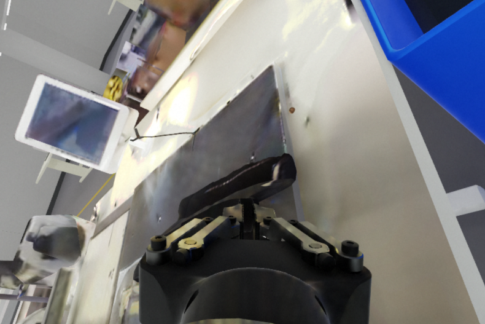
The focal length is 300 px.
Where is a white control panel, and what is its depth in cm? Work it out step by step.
Pixel: (97, 134)
Endpoints: (74, 161), (100, 96)
Size in pixels = √((100 - 74)² + (161 - 96)²) = 70 px
Real size ≈ 15.2 cm
Distance from the camera = focal length · real size / size in pixels = 300 · 15.2 / 70 = 65.1 cm
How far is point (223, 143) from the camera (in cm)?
45.0
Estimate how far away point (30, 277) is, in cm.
87.3
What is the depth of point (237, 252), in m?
0.132
